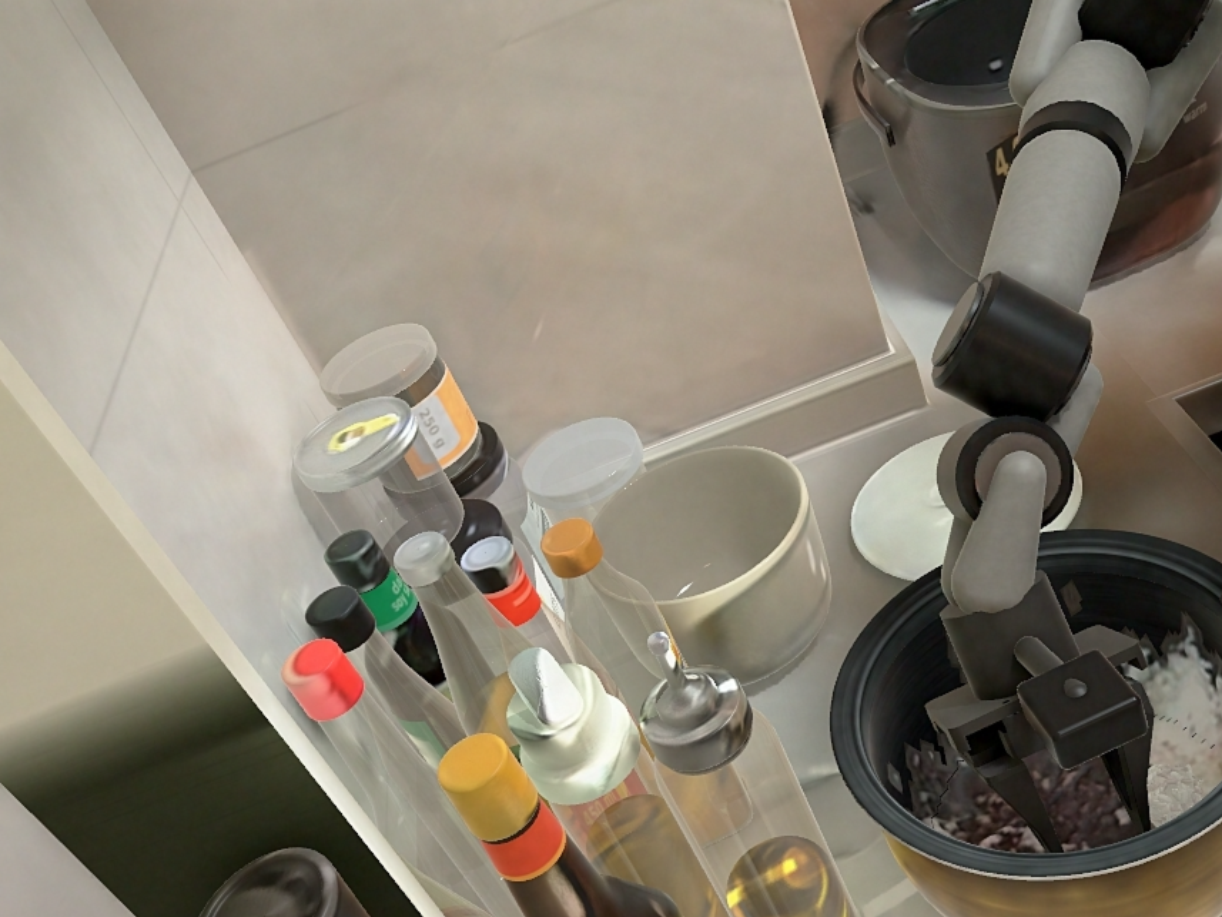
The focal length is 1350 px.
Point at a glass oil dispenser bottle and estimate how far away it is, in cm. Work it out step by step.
Position in the image: (743, 826)
Endpoints: (711, 882), (818, 827)
Size in pixels = √((818 - 711)² + (882 - 827)²) = 120 px
Real size ≈ 6.4 cm
Depth = focal length · real size / size in pixels = 1350 · 6.4 / 120 = 72.0 cm
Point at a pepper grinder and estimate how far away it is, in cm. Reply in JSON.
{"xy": [278, 903], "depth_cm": 49.3}
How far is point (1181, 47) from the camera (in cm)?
77.1
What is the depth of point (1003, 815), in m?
0.790
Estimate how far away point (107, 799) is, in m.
0.493
